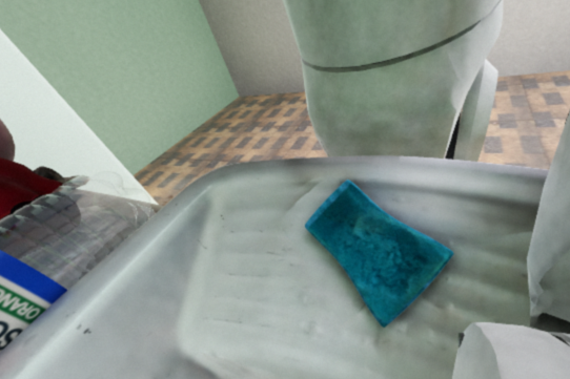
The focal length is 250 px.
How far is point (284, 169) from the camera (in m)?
0.28
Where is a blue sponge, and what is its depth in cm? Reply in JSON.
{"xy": [387, 280], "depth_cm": 20.0}
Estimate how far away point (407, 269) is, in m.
0.20
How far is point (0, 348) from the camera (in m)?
0.19
